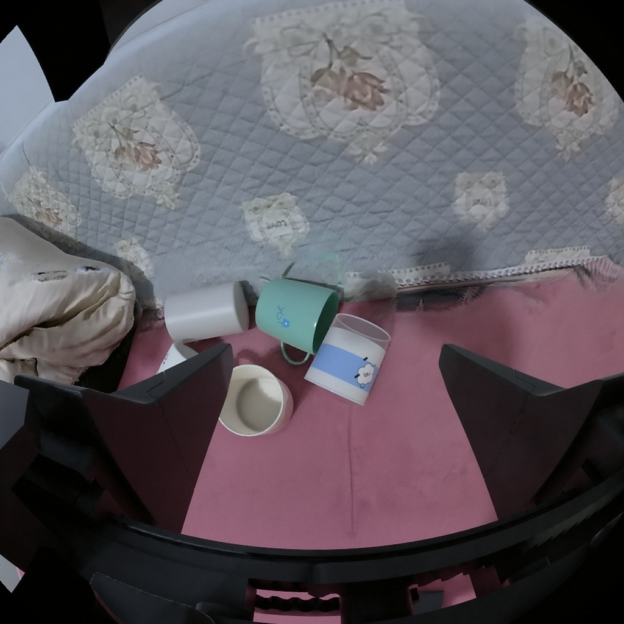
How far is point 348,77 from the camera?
22.3 cm

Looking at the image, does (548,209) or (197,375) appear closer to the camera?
(197,375)

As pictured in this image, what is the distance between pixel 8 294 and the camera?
244 millimetres

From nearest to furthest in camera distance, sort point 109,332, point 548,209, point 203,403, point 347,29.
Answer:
1. point 203,403
2. point 347,29
3. point 548,209
4. point 109,332

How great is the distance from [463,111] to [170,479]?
389mm

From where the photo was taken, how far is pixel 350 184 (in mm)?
336

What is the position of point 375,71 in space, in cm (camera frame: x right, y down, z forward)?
(6.6, -24.8, 21.4)

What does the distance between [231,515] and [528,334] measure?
1.665 feet

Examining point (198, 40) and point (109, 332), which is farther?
point (109, 332)

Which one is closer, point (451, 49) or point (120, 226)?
point (451, 49)

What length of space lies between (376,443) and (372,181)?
1.125 feet

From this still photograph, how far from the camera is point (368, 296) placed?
16.44 inches

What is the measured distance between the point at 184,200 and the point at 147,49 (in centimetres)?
22.8

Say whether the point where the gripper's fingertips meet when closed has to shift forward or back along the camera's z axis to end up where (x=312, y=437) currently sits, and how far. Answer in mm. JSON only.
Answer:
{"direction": "forward", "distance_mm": 253}

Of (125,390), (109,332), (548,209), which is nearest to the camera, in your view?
(125,390)

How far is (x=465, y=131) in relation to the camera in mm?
256

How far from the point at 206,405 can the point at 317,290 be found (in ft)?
0.908

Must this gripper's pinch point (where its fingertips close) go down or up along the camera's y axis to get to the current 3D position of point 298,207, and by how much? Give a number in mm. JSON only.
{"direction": "up", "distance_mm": 160}

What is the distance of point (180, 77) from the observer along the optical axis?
0.709ft

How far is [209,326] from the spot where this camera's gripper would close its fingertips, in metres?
0.302

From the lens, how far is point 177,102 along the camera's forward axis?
24.2 centimetres

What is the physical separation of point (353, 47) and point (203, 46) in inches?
6.12

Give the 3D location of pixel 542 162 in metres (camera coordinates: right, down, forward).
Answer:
(0.313, -0.203, 0.257)

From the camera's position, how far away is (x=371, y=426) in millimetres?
358

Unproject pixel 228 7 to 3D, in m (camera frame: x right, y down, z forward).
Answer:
(-0.086, -0.314, 0.161)

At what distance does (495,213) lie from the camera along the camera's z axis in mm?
330

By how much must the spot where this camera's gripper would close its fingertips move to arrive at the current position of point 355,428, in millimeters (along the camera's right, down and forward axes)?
(49, 143, 254)
